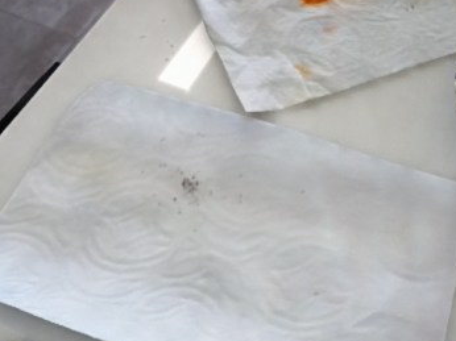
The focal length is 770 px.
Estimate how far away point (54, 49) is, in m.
1.732
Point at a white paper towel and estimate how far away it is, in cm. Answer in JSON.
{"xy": [194, 198], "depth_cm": 46.1}
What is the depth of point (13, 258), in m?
0.435
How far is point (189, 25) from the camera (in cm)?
54.5
